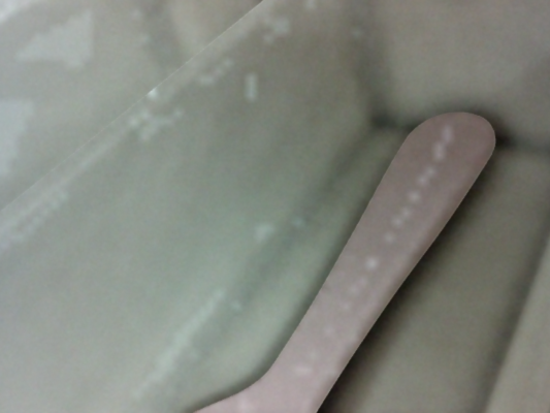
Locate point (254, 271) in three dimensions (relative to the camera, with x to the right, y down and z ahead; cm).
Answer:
(-0.5, 1.5, 13.8)

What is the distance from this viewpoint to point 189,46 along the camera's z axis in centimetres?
20.6

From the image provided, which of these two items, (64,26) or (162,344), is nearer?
(162,344)

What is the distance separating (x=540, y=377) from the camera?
6.8 centimetres

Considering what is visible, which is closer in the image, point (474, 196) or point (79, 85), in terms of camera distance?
point (474, 196)

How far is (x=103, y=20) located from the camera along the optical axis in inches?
7.55

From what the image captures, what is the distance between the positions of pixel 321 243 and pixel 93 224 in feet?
0.20

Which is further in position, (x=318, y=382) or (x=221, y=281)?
(x=221, y=281)

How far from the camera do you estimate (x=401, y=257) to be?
123 mm

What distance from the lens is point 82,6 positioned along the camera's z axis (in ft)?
0.61

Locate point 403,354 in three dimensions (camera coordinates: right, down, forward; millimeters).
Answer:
(25, 29, 117)

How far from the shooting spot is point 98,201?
0.10 meters

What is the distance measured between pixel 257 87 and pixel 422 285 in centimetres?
5.7

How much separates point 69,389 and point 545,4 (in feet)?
0.43

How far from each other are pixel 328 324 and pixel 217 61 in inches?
2.28

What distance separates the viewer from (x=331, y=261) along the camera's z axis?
139 millimetres

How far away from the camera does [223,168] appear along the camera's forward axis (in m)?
0.13
